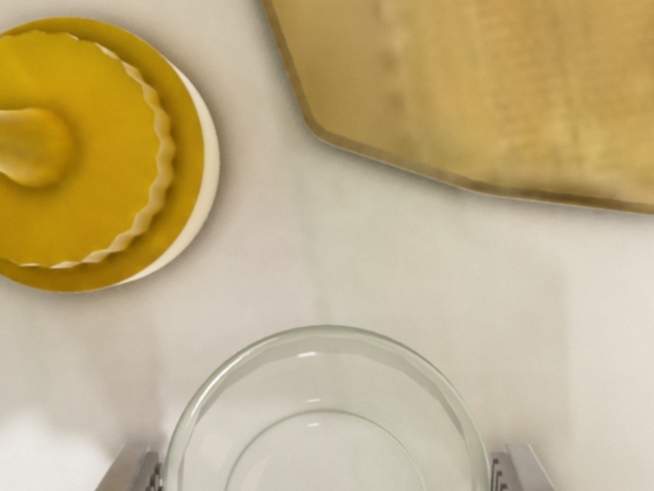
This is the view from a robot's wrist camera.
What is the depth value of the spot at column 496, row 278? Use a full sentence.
The camera's distance to the spot at column 496, row 278 comes out to 0.181 metres.
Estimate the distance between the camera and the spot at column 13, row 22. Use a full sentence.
Measured from the camera, the spot at column 13, row 22 is 0.181 metres away.
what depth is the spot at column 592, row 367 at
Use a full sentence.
The distance between the lens and the spot at column 592, row 367 is 0.181 metres.
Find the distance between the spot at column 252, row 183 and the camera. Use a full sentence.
From the lens, the spot at column 252, row 183 is about 0.181 metres away.
